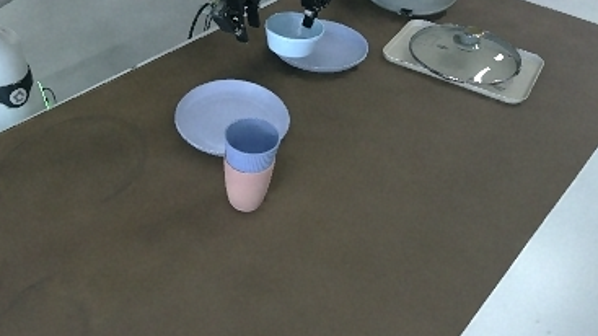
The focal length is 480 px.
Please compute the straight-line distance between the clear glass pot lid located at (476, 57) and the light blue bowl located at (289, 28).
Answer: 41.4 centimetres
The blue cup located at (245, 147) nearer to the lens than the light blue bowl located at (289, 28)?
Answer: yes
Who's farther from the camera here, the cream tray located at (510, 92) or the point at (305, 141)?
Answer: the cream tray located at (510, 92)
